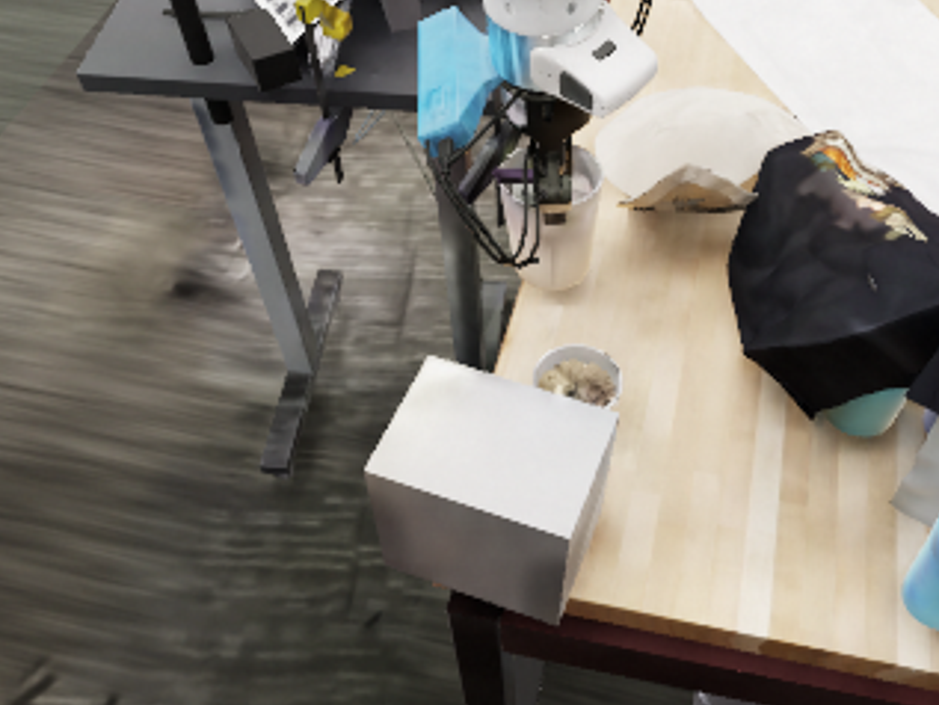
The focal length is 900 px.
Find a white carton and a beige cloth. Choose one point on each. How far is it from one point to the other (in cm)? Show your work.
White carton: at (505, 454), depth ≈ 65.8 cm
Beige cloth: at (659, 143), depth ≈ 99.8 cm
Offset across the image ≈ 38.0 cm
Depth offset = 99.8 − 65.8 = 34.0 cm
Total distance = √(offset across the image² + depth offset²) = √(38.0² + 34.0²) = 51.0 cm
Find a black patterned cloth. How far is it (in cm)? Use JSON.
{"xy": [777, 247], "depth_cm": 89.7}
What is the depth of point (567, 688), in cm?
175.5
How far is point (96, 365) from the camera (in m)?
2.154
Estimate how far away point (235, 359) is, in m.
2.171
